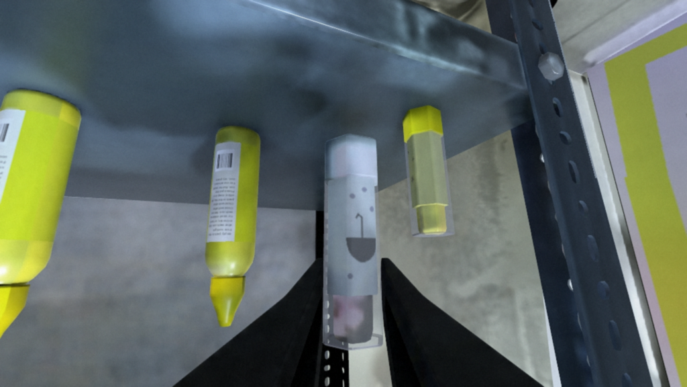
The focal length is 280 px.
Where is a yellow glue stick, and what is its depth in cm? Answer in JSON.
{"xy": [419, 119], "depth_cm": 16.3}
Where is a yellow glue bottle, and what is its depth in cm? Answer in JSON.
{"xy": [225, 213], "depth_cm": 16.6}
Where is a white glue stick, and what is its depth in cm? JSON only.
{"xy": [339, 152], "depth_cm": 10.7}
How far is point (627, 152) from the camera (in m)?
1.299
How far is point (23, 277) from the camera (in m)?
0.130
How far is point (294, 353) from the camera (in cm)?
6.1
